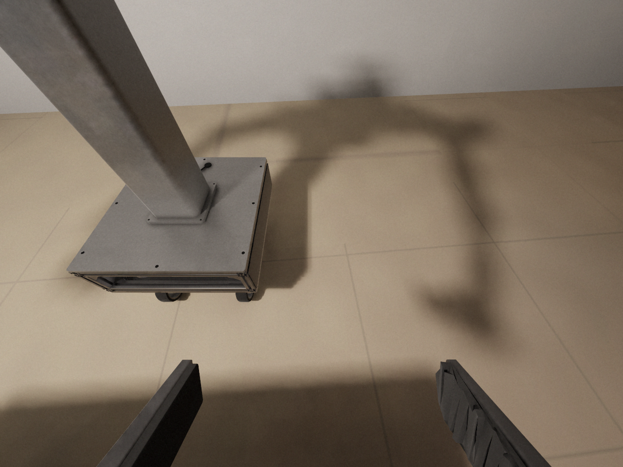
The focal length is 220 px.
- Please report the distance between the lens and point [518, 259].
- 1125 mm
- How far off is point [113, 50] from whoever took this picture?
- 413 mm
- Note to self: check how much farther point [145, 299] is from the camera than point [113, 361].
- 140 mm
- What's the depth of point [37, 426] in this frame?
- 755 mm
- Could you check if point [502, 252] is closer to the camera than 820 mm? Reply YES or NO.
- NO
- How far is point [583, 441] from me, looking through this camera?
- 733 mm
